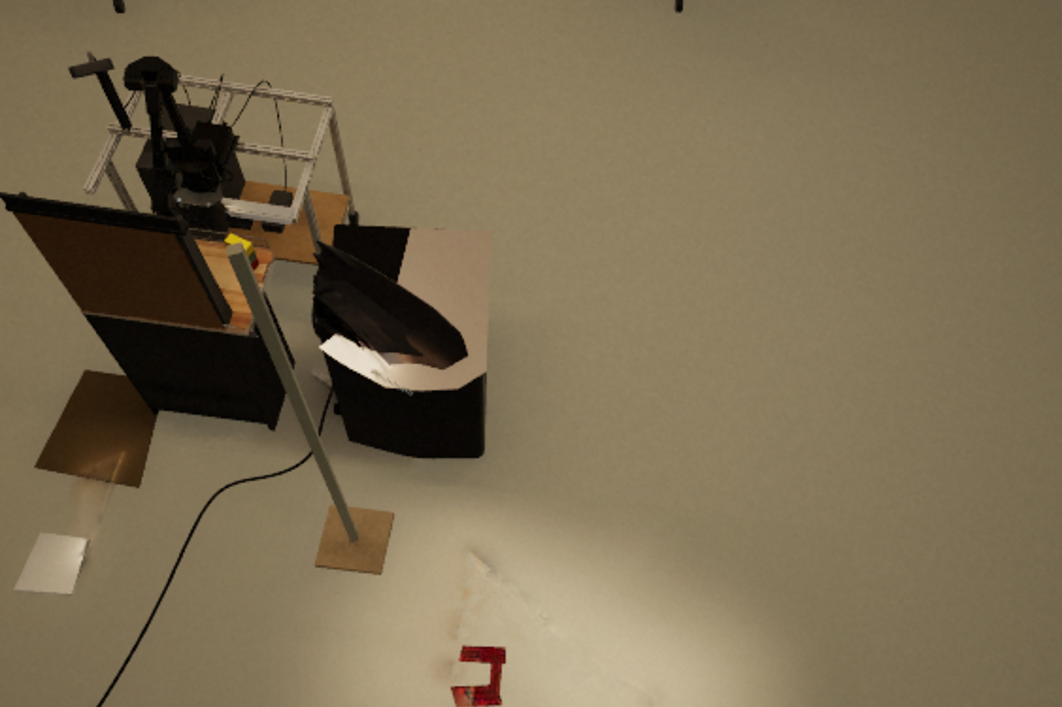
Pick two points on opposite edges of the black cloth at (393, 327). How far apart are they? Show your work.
Real size ≈ 41.1 cm
Edges: (313, 287), (459, 360)
Size in the image = √((459 − 313)² + (360 − 287)²) = 163 px
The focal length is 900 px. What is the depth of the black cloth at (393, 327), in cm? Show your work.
Depth = focal length × real size / size in the image = 900 × 41.1 / 163 = 226.9 cm
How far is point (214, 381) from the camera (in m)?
2.40
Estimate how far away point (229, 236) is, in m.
2.18
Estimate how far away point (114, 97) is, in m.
2.29
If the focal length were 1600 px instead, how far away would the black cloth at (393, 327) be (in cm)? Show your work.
Depth = focal length × real size / size in the image = 1600 × 41.1 / 163 = 403.4 cm
